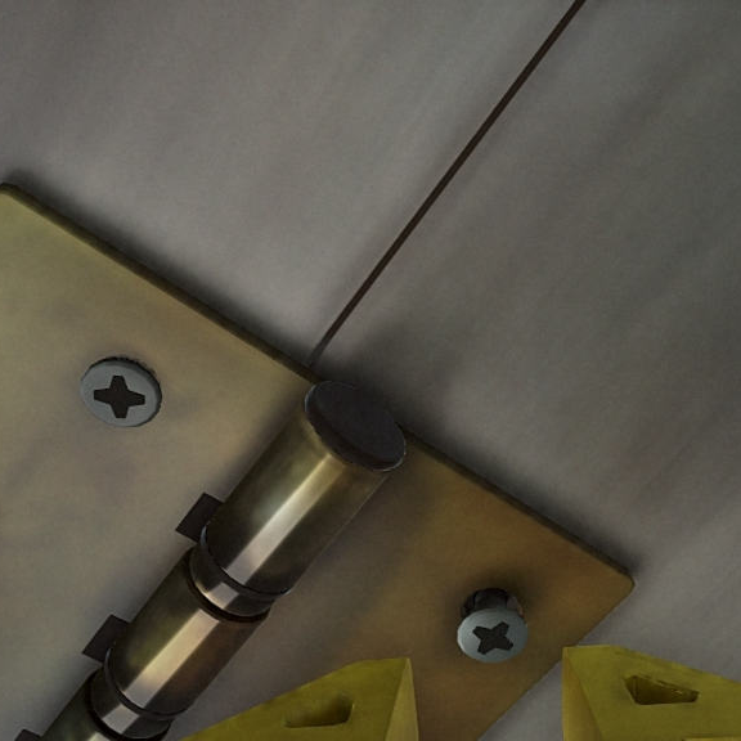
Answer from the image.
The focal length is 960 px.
end effector to the screw located at [488, 640] axial (inches): 0.4
the surface at [79, 549] up/down from approach axis (gripper frame) (inches; positive means down): -0.3
pre-approach end effector alignment for the surface at [242, 385] (inches; count right and down as positive): -0.9, -1.1
